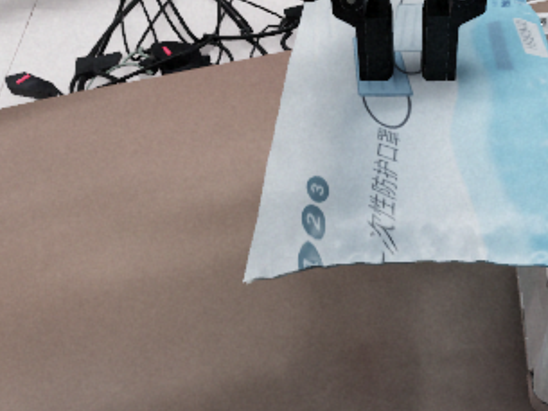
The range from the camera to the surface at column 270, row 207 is 27.3 cm.
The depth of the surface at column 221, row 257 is 47.5 cm.
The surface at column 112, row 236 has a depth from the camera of 51.6 cm.
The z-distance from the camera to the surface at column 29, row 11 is 85.7 cm.
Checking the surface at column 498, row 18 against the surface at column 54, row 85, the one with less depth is the surface at column 498, row 18.
